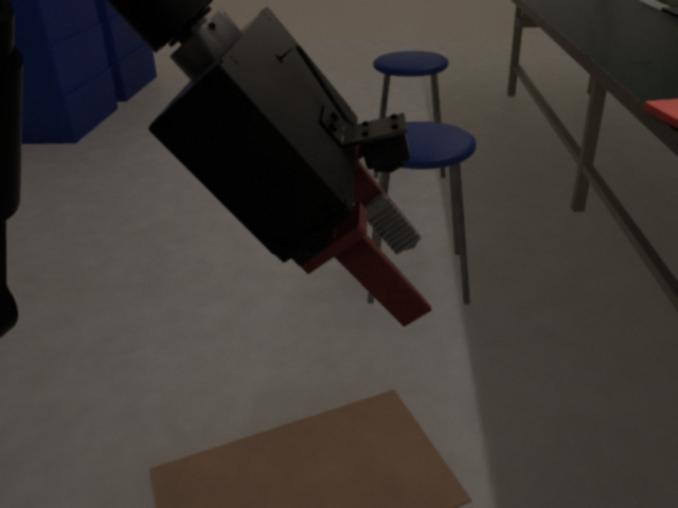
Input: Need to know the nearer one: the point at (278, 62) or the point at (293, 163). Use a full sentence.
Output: The nearer to the camera, of the point at (278, 62) and the point at (293, 163), is the point at (293, 163).
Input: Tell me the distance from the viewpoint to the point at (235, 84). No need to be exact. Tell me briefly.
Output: The point at (235, 84) is at a depth of 10 inches.
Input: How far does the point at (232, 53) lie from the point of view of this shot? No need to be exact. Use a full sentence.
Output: Measured from the camera, the point at (232, 53) is 11 inches away.
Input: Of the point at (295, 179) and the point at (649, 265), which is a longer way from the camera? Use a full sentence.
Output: Between the point at (295, 179) and the point at (649, 265), the object deeper in the scene is the point at (649, 265).
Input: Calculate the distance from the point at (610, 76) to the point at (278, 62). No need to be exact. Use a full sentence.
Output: The distance of the point at (610, 76) from the point at (278, 62) is about 36 inches.
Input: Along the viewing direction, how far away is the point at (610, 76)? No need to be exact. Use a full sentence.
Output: Relative to the camera, the point at (610, 76) sits at a depth of 41 inches.
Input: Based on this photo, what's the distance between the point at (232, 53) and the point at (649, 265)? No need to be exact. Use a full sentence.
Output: Measured point to point, the point at (232, 53) and the point at (649, 265) are 63 inches apart.
